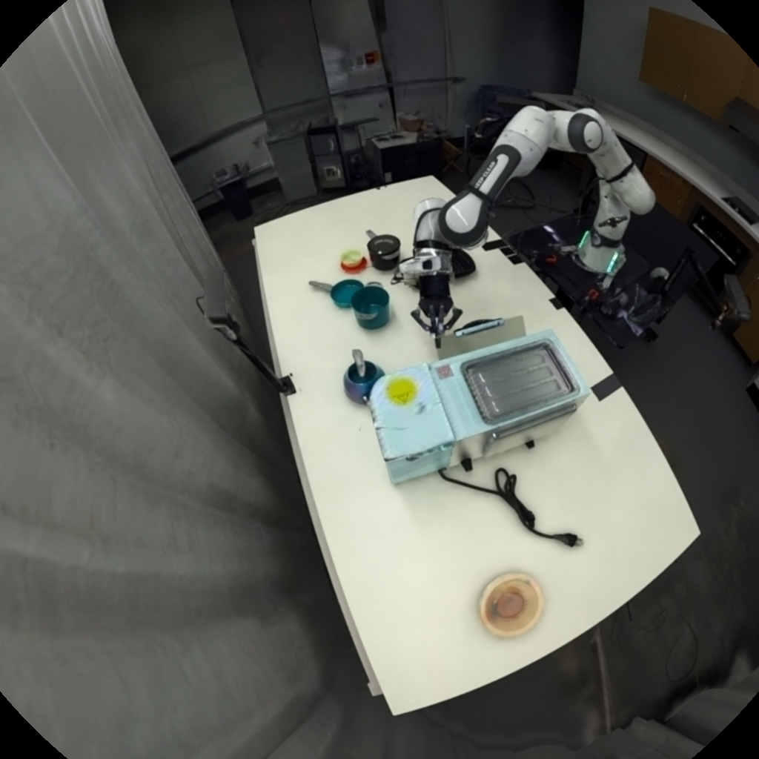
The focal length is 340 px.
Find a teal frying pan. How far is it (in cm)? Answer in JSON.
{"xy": [339, 297], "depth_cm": 108.7}
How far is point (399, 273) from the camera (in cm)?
111.9
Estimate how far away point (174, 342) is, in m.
0.698
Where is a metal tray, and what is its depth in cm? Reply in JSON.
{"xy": [499, 377], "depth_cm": 66.2}
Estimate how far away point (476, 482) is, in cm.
74.9
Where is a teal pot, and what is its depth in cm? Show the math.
Pixel: (366, 305)
Endpoints: (365, 285), (379, 328)
Apparent size = √((379 − 365)² + (328 − 285)²) = 45 px
Actual size ≈ 13.9 cm
Depth = focal length × actual size ÷ apparent size = 340 × 13.9 ÷ 45 = 105.0 cm
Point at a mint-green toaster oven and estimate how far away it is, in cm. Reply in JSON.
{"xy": [411, 434], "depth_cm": 60.8}
